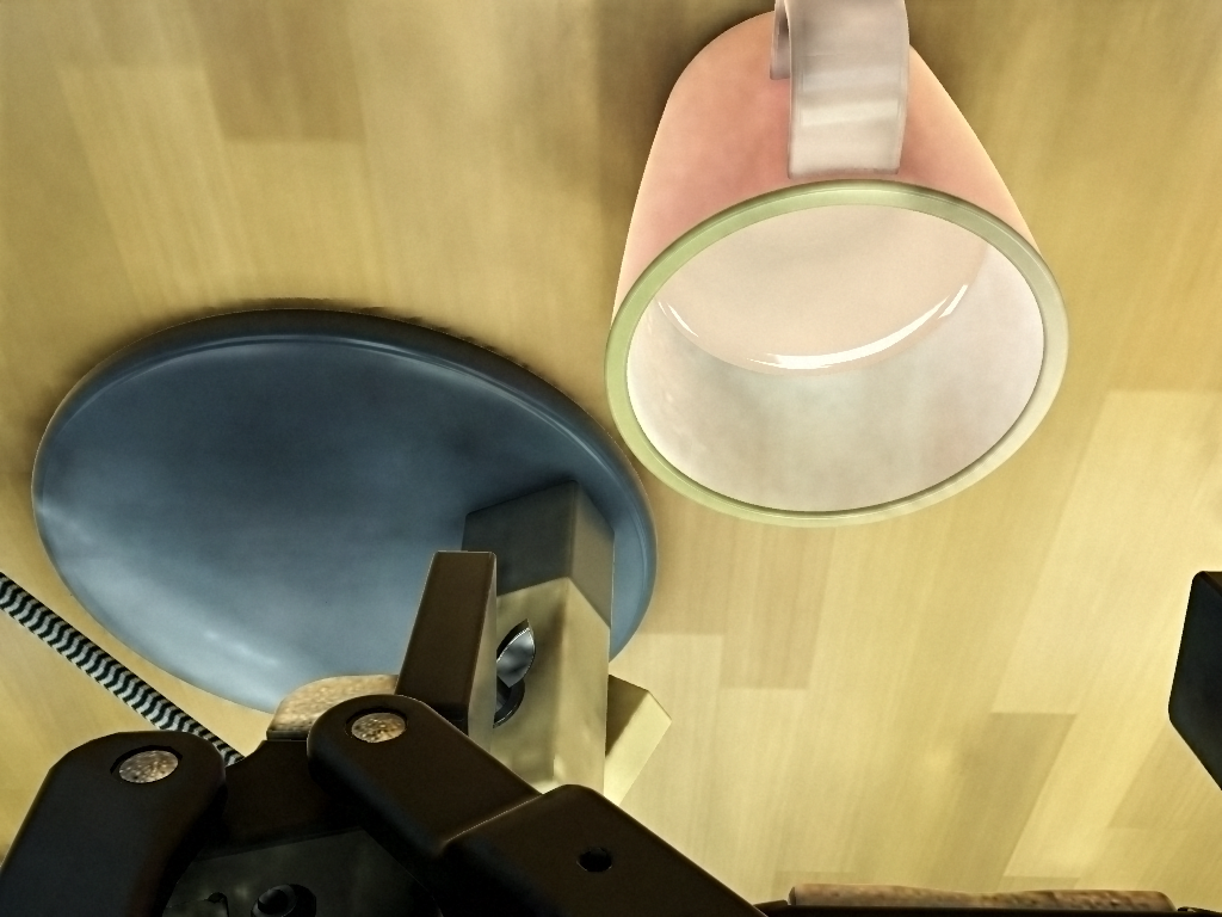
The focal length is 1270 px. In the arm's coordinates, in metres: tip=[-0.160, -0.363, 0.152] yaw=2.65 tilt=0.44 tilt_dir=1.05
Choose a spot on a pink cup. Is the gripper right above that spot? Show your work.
Pink cup: at (815, 213)
Going straight down, the gripper lands at: (791, 294)
Offset right in the picture ≈ 0.003 m
Offset up in the picture ≈ 0.016 m
Picture right, in the arm's axes = (cos(yaw), sin(yaw)) = (cos(2.65), sin(2.65)) = (-0.882, 0.472)
Picture up, in the arm's axes = (-sin(yaw), cos(yaw)) = (-0.472, -0.882)
Move = offset right × picture right + offset up × picture up = 0.003 × (-0.882, 0.472) + 0.016 × (-0.472, -0.882) = (-0.010, -0.013) m
Goal = tip + move = (-0.160, -0.363) + (-0.010, -0.013) = (-0.170, -0.376) m
Length of the move = √((-0.010)² + (-0.013)²) = 0.016 m
Lined up (within 0.02 m)? 0.016 < 0.02, so yes
